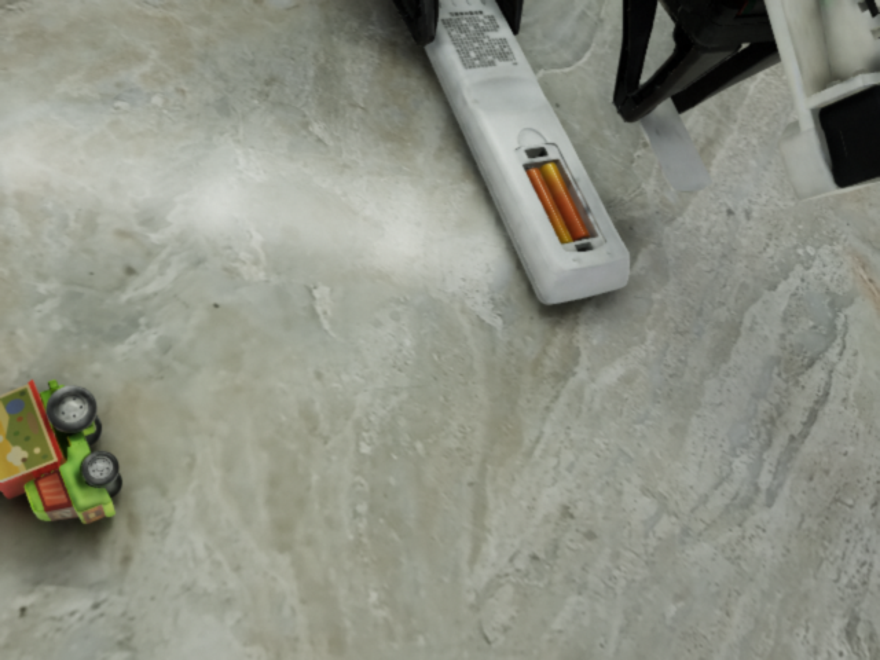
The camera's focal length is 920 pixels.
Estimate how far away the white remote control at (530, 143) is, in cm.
47.5
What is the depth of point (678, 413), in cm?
43.3
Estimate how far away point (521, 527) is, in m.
0.38
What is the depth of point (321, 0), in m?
0.47
